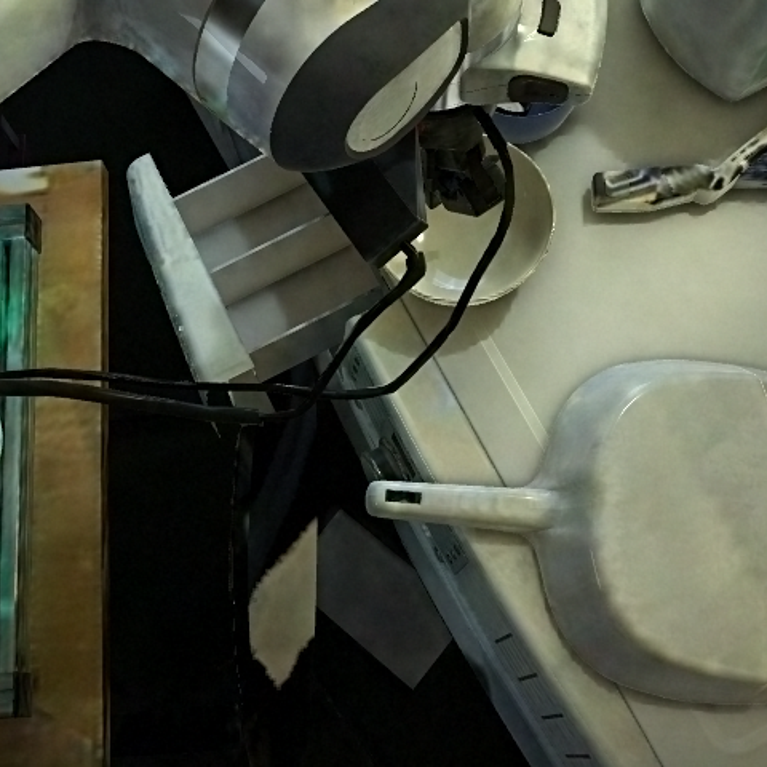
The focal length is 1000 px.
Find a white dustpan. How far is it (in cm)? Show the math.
Position in the image: (665, 566)
Edges: (598, 373), (598, 672)
Apparent size = 672 - 373 = 299 px
Actual size: about 21.9 cm
Distance = focal length * actual size / apparent size = 1000 * 21.9 / 299 = 73.2 cm
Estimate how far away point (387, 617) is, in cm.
173.7
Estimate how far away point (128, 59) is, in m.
2.114
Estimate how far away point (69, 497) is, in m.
0.974
